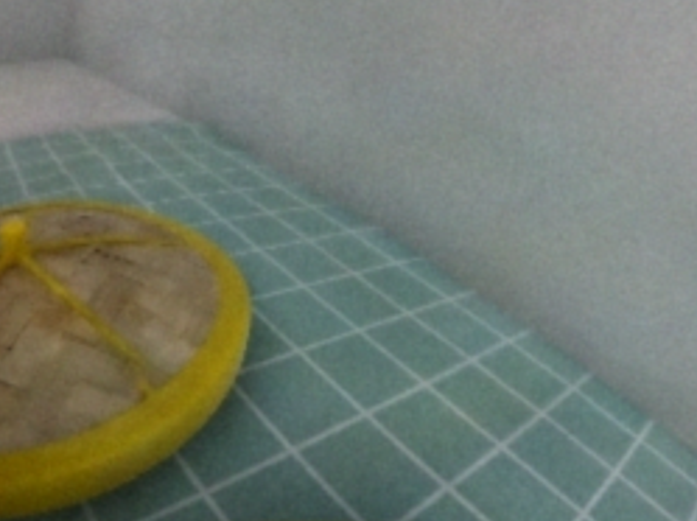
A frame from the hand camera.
point (438, 236) behind the bamboo steamer lid at pixel (9, 329) (depth): 18.9 centimeters
distance from point (468, 127) to point (631, 348): 17.1 centimeters
point (631, 348) or point (398, 214) farther away: point (398, 214)
spatial distance point (292, 71) to the bamboo steamer lid at pixel (9, 329): 34.5 centimeters
direct distance point (603, 57)–point (118, 460): 29.7 centimeters
